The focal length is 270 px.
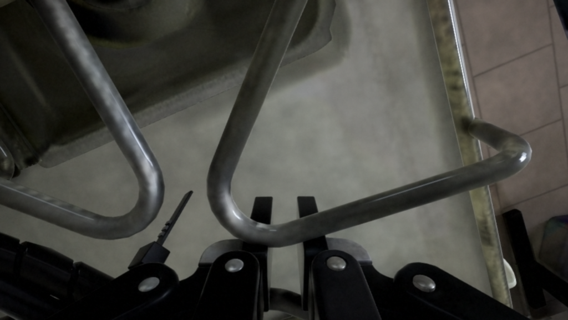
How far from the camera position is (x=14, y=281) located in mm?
80

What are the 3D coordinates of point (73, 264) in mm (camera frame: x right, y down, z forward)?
(-68, 34, 88)

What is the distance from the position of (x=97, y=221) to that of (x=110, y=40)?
13.9cm

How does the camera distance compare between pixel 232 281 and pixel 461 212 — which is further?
pixel 461 212

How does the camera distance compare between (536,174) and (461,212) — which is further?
(536,174)

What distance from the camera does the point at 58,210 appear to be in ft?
0.253

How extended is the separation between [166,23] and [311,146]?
0.118 m

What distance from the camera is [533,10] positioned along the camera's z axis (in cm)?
98.1

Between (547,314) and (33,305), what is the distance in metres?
2.064

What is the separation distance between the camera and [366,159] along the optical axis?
0.588ft

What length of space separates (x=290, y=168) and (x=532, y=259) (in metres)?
1.591

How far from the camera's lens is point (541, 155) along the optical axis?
114.0cm

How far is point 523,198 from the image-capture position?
3.918 feet

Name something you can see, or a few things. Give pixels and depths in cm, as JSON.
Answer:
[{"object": "grate", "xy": [475, 179], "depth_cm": 7.0}]

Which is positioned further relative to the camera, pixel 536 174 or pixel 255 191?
pixel 536 174

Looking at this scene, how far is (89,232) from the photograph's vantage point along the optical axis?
7.8 cm

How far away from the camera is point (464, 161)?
0.108 m

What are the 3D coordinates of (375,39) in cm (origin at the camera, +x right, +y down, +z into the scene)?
(5.3, -7.0, 15.7)
